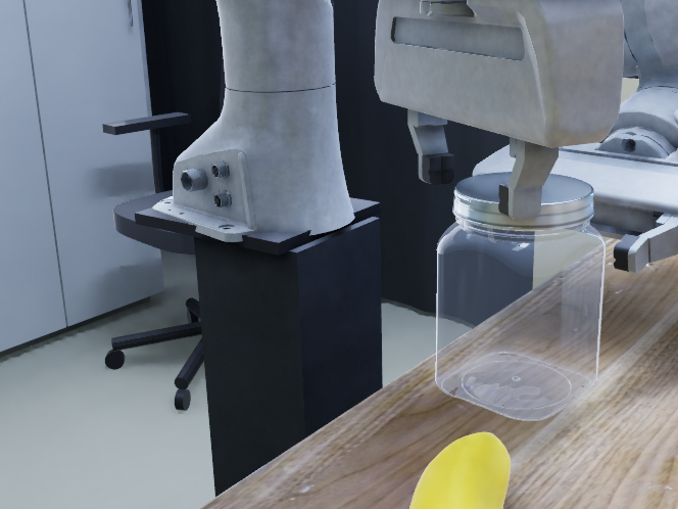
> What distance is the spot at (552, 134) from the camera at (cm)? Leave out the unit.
41.8
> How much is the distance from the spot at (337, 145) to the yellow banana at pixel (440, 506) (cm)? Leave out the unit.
56.6
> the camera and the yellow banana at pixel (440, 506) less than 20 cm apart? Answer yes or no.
No.
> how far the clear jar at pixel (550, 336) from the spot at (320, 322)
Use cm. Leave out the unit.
41.7
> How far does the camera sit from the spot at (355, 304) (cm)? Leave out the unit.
95.3
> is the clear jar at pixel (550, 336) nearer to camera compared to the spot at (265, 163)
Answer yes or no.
Yes.
